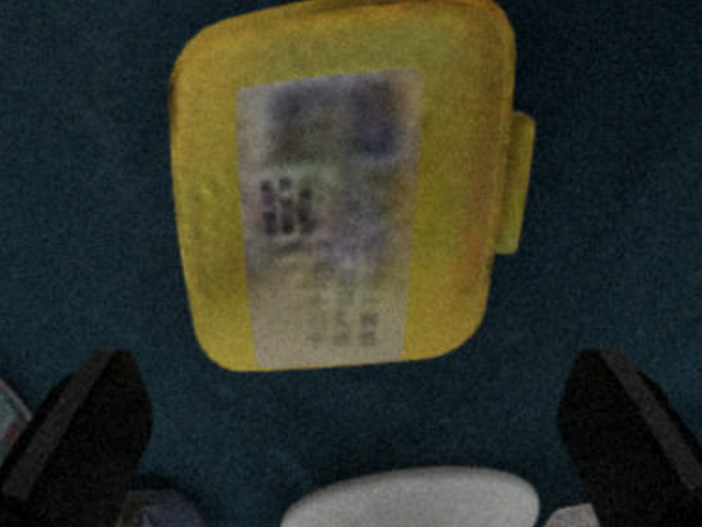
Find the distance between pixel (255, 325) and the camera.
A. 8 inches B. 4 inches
B.

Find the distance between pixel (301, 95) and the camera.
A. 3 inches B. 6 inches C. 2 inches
A.

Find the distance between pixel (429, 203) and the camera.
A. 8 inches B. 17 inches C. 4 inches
C.

